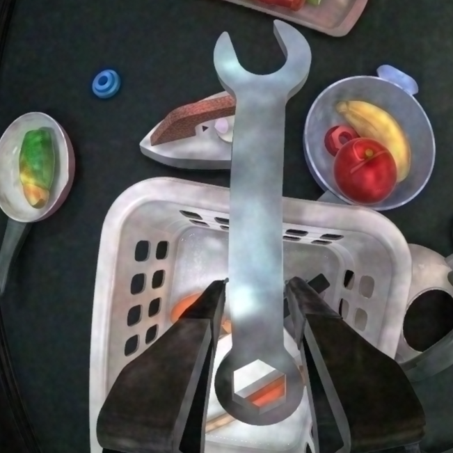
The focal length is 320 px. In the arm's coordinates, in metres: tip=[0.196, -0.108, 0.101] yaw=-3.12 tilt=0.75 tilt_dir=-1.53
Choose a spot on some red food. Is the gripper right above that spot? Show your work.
Red food: at (370, 168)
Going straight down, the gripper lands at: (259, 258)
Error right in the image ≈ 0.088 m
Error up in the image ≈ 0.071 m
Image right, in the arm's axes = (cos(yaw), sin(yaw)) = (cos(-3.12), sin(-3.12)) = (-1.000, -0.022)
Image up, in the arm's axes = (-sin(yaw), cos(yaw)) = (0.022, -1.000)
Move = error right × image right + error up × image up = 0.088 × (-1.000, -0.022) + 0.071 × (0.022, -1.000) = (-0.086, -0.073) m
Target = tip + move = (0.196, -0.108) + (-0.086, -0.073) = (0.110, -0.181) m
Distance to move = √((-0.086)² + (-0.073)²) = 0.113 m
Lined up (within 0.02 m)? 0.113 ≥ 0.02, so no
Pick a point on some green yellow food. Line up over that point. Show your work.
Green yellow food: at (39, 184)
Going straight down, the gripper lands at: (259, 258)
Error right in the image ≈ -0.224 m
Error up in the image ≈ 0.067 m
Image right, in the arm's axes = (cos(yaw), sin(yaw)) = (cos(-3.12), sin(-3.12)) = (-1.000, -0.022)
Image up, in the arm's axes = (-sin(yaw), cos(yaw)) = (0.022, -1.000)
Move = error right × image right + error up × image up = -0.224 × (-1.000, -0.022) + 0.067 × (0.022, -1.000) = (0.225, -0.062) m
Target = tip + move = (0.196, -0.108) + (0.225, -0.062) = (0.421, -0.170) m
Distance to move = √(0.225² + (-0.062)²) = 0.233 m
Lined up before the move (within 0.02 m)? 0.233 ≥ 0.02, so no
